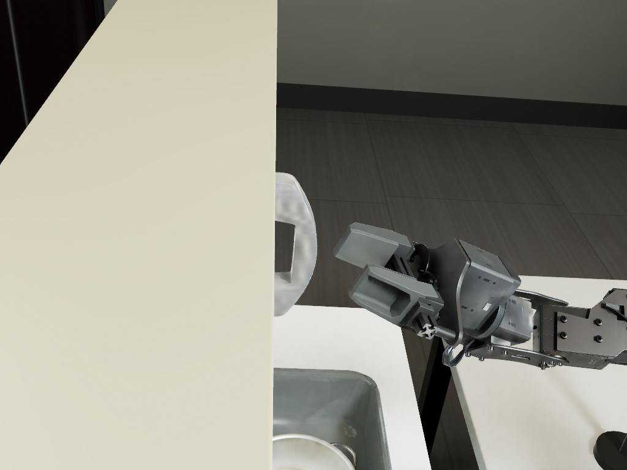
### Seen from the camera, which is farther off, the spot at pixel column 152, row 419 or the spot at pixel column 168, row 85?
The spot at pixel column 168, row 85

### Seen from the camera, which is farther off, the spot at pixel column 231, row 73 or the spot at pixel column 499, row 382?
The spot at pixel column 499, row 382

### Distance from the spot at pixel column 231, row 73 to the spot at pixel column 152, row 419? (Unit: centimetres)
27.5 cm

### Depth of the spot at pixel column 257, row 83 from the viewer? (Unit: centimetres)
41.7 cm

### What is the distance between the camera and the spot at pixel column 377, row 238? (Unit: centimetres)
44.4 cm

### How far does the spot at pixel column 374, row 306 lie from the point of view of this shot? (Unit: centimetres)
41.4 cm

